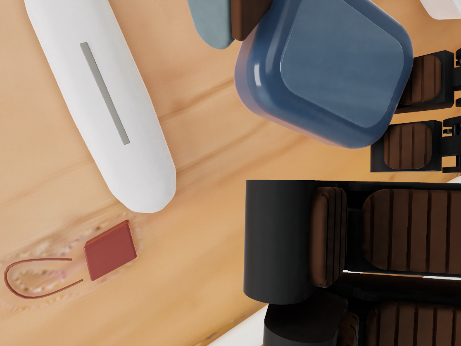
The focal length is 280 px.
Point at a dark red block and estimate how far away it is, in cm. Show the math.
Location: (101, 255)
Opposite edges: (100, 233), (118, 267)
Span in pixels = sqrt((118 - 100)**2 + (267 - 233)**2) = 38 px
Actual span ~ 2.1 cm
Distance from the camera = focal length * actual span / span in pixels = 280 * 2.1 / 38 = 15.5 cm
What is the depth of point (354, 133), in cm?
10.2
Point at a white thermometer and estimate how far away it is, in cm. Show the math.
Location: (85, 73)
Opposite edges: (69, 111), (142, 79)
Span in pixels = sqrt((142 - 69)**2 + (111 - 79)**2) = 80 px
Actual span ~ 3.5 cm
Distance from the camera = focal length * actual span / span in pixels = 280 * 3.5 / 80 = 12.2 cm
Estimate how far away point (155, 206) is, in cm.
14.4
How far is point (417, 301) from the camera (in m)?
0.061
